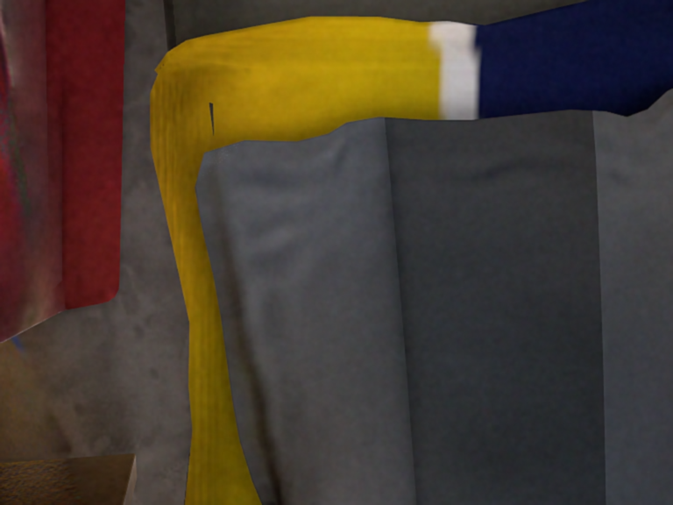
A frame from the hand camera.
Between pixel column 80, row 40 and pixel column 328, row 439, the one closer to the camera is pixel column 328, row 439.
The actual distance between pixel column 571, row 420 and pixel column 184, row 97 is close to 9.2 cm.
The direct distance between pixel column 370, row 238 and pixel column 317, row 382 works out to 2.8 cm.
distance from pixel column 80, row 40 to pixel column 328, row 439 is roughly 80.3 cm
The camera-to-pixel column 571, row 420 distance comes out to 14.3 cm.
